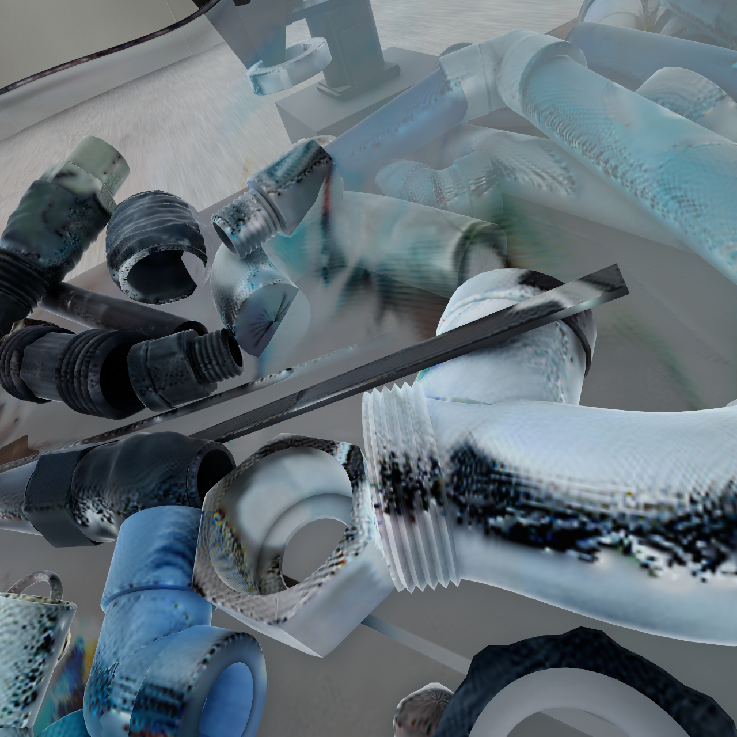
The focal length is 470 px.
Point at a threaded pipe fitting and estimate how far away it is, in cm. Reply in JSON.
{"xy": [277, 187], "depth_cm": 18.2}
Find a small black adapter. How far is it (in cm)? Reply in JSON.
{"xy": [194, 365], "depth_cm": 18.1}
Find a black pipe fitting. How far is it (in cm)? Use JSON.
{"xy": [141, 237], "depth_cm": 23.5}
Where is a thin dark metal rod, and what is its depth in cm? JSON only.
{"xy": [504, 321], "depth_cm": 10.9}
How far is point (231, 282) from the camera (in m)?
0.188
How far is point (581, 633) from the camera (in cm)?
7.1
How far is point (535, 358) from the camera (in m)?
0.110
